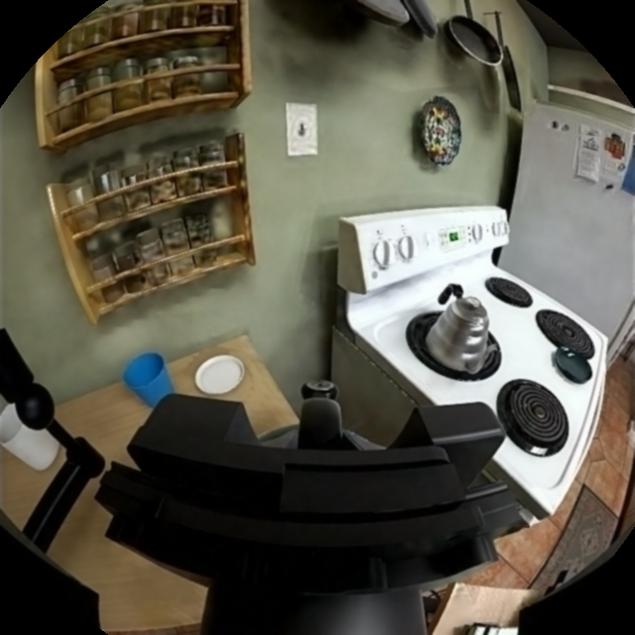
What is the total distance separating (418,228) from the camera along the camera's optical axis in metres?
0.540

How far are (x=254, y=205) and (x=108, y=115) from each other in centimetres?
32.3

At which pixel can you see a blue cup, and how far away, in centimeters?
[152, 367], 45.3 centimeters

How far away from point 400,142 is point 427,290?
42.0cm

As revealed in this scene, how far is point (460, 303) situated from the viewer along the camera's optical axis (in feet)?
1.532

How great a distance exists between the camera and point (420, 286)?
2.282ft

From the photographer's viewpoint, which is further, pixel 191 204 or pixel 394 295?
pixel 394 295

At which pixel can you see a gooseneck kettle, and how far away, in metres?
(468, 345), 0.442 metres

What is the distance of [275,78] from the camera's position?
338mm

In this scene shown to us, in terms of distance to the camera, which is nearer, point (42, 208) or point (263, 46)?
point (42, 208)

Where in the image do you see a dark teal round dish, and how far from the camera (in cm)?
(571, 364), 44.7 cm

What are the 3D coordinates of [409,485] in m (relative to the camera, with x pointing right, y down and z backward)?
(0.014, 0.026, -0.033)

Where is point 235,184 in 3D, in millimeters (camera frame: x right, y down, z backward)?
(-137, -223, -385)

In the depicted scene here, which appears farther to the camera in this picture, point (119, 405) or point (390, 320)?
point (390, 320)

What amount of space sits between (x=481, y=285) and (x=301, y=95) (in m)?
0.781

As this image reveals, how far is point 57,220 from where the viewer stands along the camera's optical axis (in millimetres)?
215

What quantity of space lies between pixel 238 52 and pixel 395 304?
640 mm

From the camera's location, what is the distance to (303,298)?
0.656 meters

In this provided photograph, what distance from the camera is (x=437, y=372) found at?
0.481 m

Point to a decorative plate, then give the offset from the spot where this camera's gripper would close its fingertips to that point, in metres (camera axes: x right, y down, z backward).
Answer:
[440, 124], offset (0.355, -0.633, -0.405)

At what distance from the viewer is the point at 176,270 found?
39.9cm
